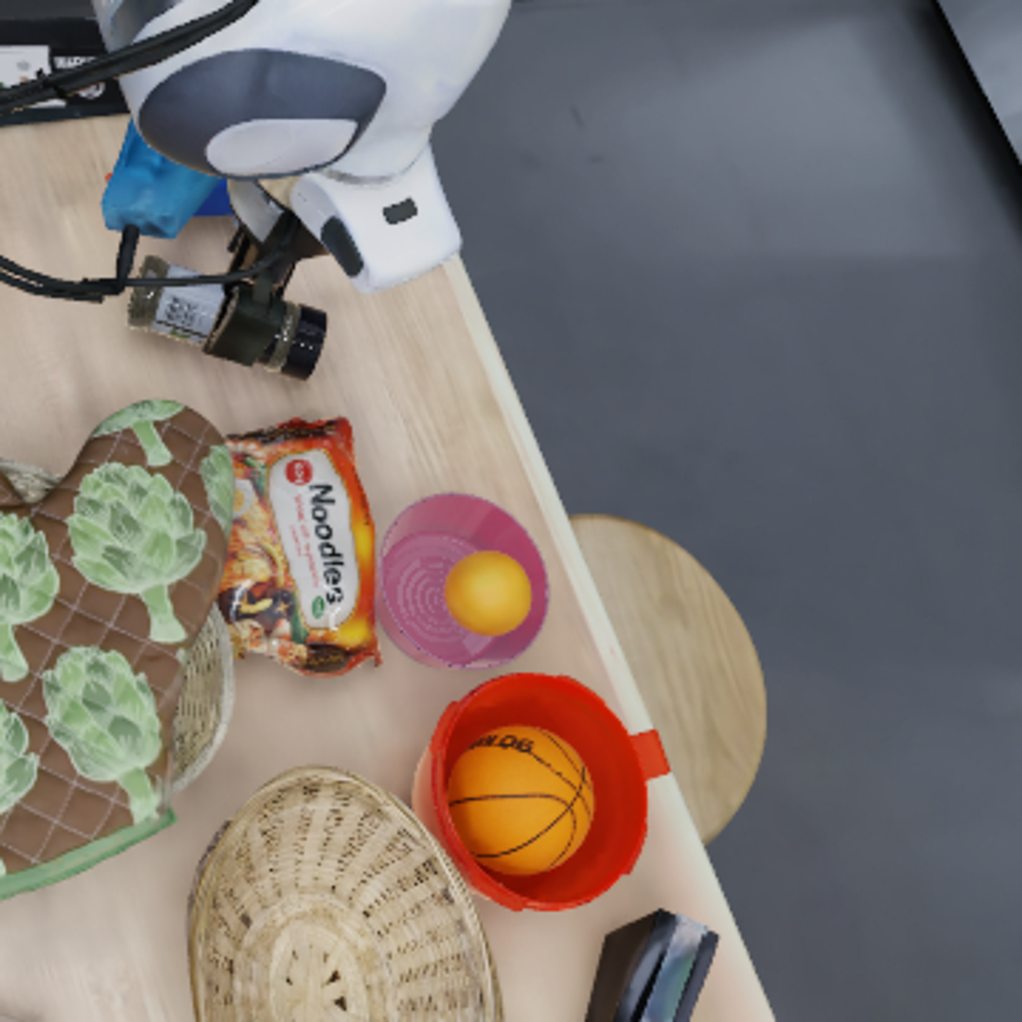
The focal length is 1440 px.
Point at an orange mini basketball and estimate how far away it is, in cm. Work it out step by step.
Position in the image: (546, 793)
Opposite edges: (519, 726), (519, 873)
Apparent size = 873 − 726 = 147 px
True size ≈ 8.6 cm
Distance = focal length × true size / apparent size = 1440 × 8.6 / 147 = 84.2 cm
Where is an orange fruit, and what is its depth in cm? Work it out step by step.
Position in the image: (484, 600)
Opposite edges: (443, 593), (530, 593)
Apparent size = 530 − 443 = 87 px
True size ≈ 5.5 cm
Distance = focal length × true size / apparent size = 1440 × 5.5 / 87 = 91.0 cm
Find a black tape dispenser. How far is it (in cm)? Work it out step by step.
Position in the image: (654, 958)
Opposite edges: (599, 958), (703, 984)
Apparent size = √((703 − 599)² + (984 − 958)²) = 107 px
True size ≈ 6.6 cm
Distance = focal length × true size / apparent size = 1440 × 6.6 / 107 = 88.8 cm
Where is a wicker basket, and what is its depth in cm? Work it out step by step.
Position in the image: (251, 960)
Opposite edges: (195, 894), (471, 894)
Apparent size = 471 − 195 = 276 px
True size ≈ 15.8 cm
Distance = focal length × true size / apparent size = 1440 × 15.8 / 276 = 82.4 cm
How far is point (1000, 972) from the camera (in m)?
2.25
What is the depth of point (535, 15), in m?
2.58
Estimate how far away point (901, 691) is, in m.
2.36
